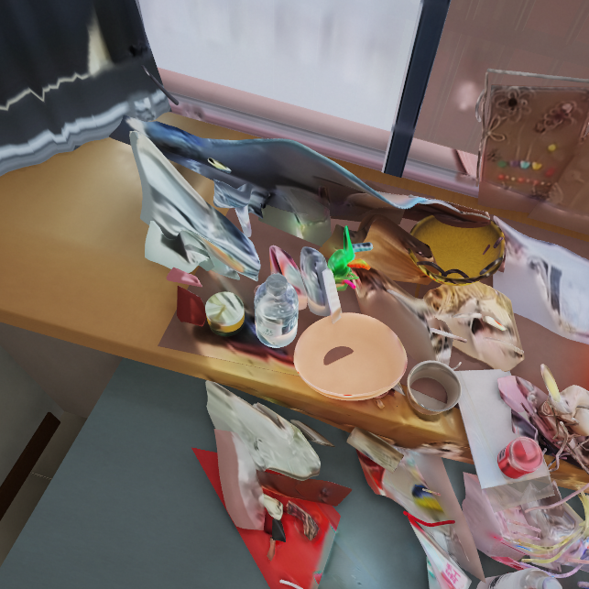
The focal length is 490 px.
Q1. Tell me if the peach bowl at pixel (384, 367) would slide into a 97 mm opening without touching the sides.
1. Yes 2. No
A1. 2

